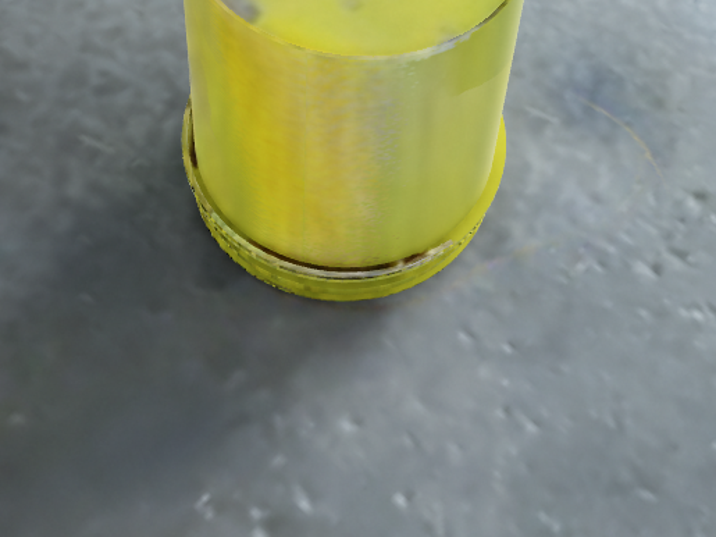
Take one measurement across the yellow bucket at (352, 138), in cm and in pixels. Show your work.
Actual size ≈ 25.1 cm
Opposite edges: (190, 85), (507, 85)
Apparent size = 507 − 190 = 317 px
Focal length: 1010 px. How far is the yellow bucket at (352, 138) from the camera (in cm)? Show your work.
Distance = focal length × actual size ÷ apparent size = 1010 × 25.1 ÷ 317 = 80.0 cm
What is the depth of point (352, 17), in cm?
69.9
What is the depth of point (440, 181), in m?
0.84
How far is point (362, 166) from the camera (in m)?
0.78
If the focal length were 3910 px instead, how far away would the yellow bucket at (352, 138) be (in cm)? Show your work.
Distance = focal length × actual size ÷ apparent size = 3910 × 25.1 ÷ 317 = 309.6 cm
